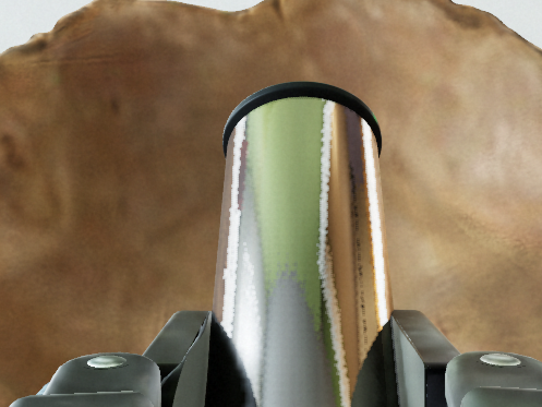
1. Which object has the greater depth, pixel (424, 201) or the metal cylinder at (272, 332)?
Pixel (424, 201).
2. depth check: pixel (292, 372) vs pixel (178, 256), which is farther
Pixel (178, 256).
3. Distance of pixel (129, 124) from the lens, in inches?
9.4 inches.
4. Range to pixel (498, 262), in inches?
8.4 inches.
